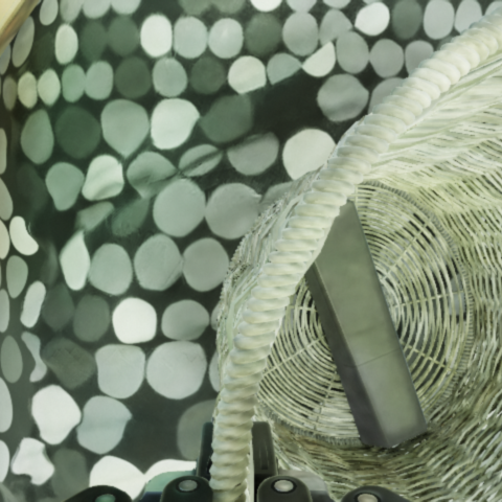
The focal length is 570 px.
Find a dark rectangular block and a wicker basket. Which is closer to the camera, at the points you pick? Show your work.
Dark rectangular block: at (381, 372), depth ≈ 38.9 cm
Wicker basket: at (470, 80), depth ≈ 16.2 cm
Compare the depths: 16.2 < 38.9
Answer: wicker basket
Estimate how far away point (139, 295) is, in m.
0.467
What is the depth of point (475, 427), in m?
0.390
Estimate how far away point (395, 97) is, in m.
0.127
